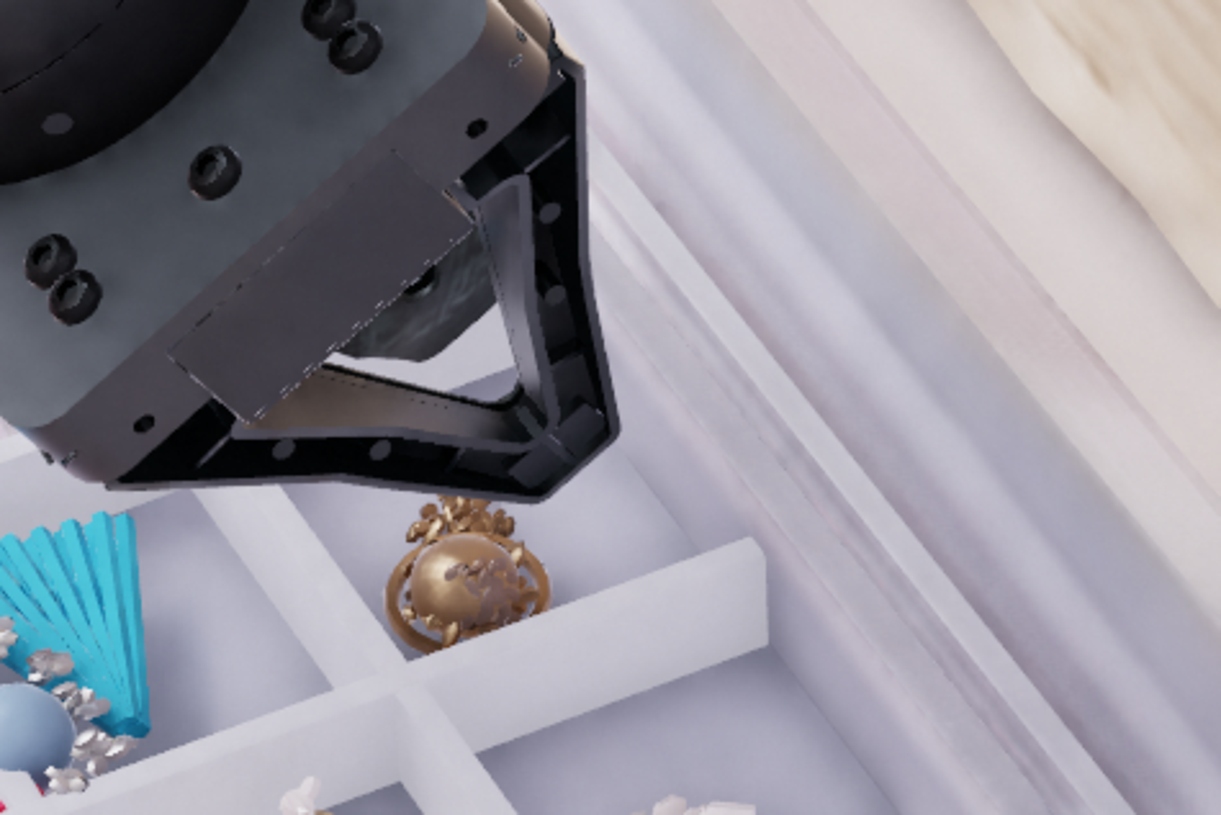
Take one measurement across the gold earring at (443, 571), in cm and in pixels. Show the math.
Real span ≈ 1.7 cm
Endpoints: (383, 594), (524, 542)
Apparent span = √((524 − 383)² + (594 − 542)²) = 150 px
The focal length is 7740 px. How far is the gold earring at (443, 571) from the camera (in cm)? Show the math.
Depth = focal length × real span / apparent span = 7740 × 1.7 / 150 = 87.7 cm
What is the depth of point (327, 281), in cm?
78.0
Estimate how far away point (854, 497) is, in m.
0.87
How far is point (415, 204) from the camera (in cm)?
77.9
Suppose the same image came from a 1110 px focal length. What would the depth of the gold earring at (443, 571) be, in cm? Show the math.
Depth = focal length × real span / apparent span = 1110 × 1.7 / 150 = 12.6 cm
